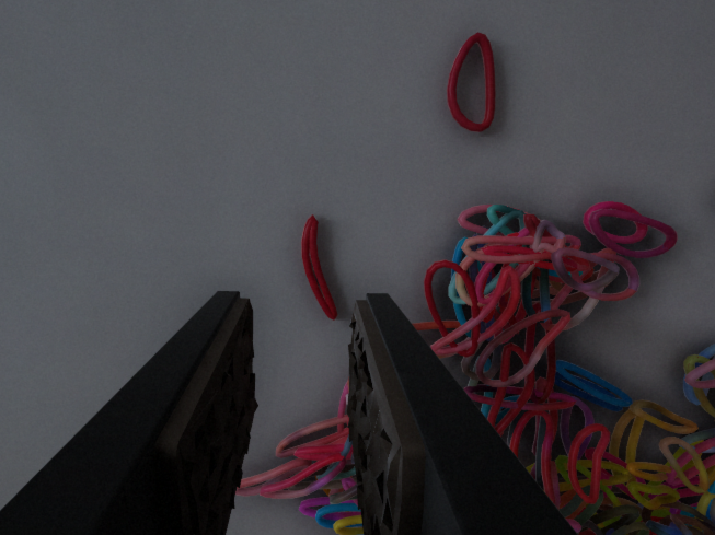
- will need to grip the red band at (488,119), how wide is it
Use cm. Number only.
= 1.0
- For this image, determine the depth of the red rubber band at (310,224). Use cm. Number only.
= 10.5
